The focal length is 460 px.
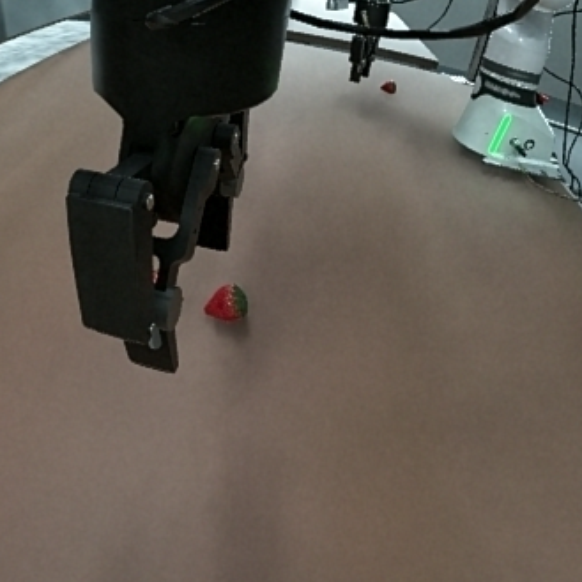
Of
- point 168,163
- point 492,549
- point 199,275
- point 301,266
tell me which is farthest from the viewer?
point 301,266

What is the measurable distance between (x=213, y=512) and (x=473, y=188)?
62.1cm

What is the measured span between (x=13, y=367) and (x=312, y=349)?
258 millimetres

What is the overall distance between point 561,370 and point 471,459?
0.529 feet

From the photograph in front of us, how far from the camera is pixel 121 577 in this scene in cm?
23.8

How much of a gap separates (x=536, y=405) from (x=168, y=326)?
0.349 metres

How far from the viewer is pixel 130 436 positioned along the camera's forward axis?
315mm

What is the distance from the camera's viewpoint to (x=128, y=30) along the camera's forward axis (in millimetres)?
120

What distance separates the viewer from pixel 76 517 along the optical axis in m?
0.261

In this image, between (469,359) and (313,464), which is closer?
(313,464)

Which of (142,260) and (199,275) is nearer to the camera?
(142,260)

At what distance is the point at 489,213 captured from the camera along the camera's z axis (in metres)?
0.637

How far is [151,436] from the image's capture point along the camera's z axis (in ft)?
1.044

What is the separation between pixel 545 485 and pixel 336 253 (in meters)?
0.322

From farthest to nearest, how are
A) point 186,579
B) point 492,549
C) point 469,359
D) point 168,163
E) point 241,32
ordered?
point 469,359
point 492,549
point 186,579
point 168,163
point 241,32

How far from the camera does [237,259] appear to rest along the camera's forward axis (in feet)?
1.578

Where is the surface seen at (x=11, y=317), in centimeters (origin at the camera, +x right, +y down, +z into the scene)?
(-25.5, 3.2, 37.1)

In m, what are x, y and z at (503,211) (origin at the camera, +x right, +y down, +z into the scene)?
(0.325, -0.117, 0.649)

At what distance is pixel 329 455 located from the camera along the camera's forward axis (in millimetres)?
327

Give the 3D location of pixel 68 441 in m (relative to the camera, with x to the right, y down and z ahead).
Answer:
(-0.163, 0.112, 0.301)

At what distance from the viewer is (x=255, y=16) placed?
0.126m

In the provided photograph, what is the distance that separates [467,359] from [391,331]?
3.07 inches

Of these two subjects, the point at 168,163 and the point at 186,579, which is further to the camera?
the point at 186,579
